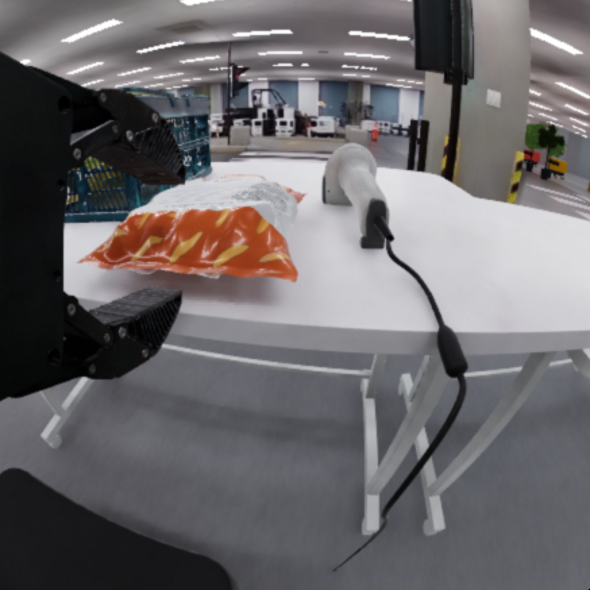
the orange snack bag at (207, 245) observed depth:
0.202 m
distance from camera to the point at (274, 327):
0.197 m
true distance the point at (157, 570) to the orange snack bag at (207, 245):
0.548 m
